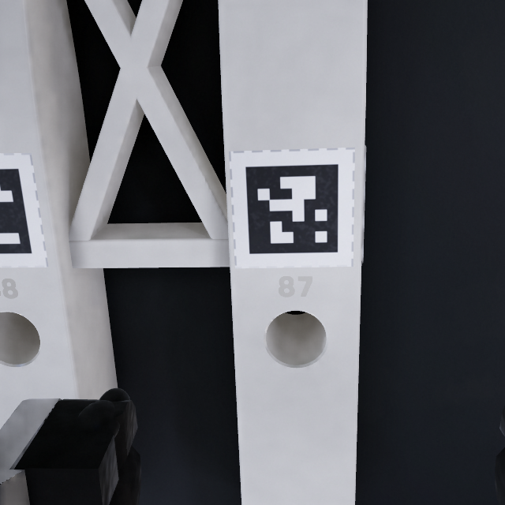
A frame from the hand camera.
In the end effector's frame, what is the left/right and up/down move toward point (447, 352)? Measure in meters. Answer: 0.045 to the right, 0.028 down
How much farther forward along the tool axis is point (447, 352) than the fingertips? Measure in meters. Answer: 0.085
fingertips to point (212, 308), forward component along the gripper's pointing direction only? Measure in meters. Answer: 0.087
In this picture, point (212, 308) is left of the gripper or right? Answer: left
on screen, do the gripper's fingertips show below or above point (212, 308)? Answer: below
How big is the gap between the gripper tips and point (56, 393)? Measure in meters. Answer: 0.088
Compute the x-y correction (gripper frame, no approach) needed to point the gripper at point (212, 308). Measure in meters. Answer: 0.023 to the left, 0.016 down
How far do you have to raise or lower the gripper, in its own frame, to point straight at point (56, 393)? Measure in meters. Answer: 0.028 down
